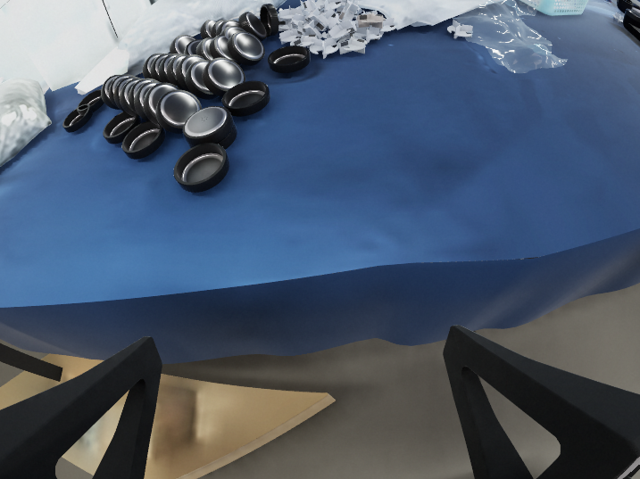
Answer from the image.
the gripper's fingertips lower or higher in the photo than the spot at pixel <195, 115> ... lower
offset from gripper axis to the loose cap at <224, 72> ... 0.086 m to the left and 0.099 m up
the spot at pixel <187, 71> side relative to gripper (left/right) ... left
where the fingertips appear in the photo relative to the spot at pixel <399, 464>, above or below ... above
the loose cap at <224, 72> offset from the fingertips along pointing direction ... 0.351 m
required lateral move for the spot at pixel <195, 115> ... left
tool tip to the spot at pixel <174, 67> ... 0.419 m
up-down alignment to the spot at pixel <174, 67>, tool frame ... 0.113 m up
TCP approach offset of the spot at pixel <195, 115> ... 0.292 m
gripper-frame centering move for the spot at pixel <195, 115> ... 0.110 m to the left and 0.050 m up
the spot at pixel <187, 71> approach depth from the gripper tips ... 0.352 m
